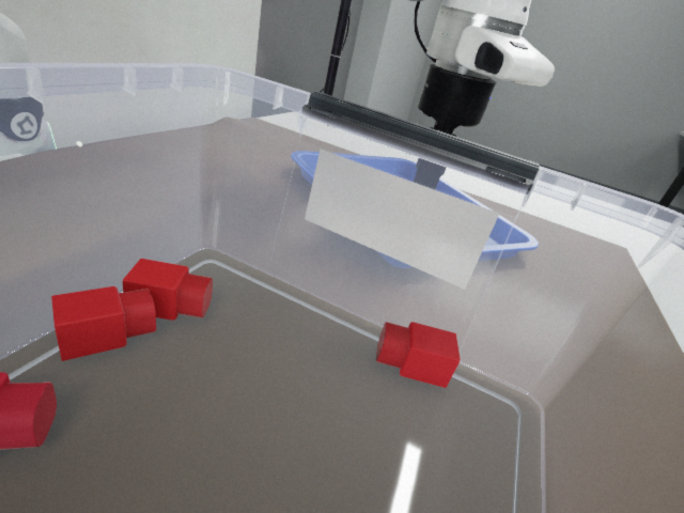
depth of the red block at column 415, row 351 - 29.7 centimetres
the spot at pixel column 490, row 61 distance from viewpoint - 36.9 centimetres
the spot at pixel column 11, row 32 to the spot at pixel column 115, row 345 depth separation - 24.3 centimetres
shallower of the spot at pixel column 160, row 308 and the spot at pixel column 73, row 15 - the spot at pixel column 160, row 308
the spot at pixel column 121, row 301 distance from viewpoint - 27.4 centimetres
3D distance between the red block at column 415, row 351 and the spot at pixel column 393, row 344 - 1.6 centimetres
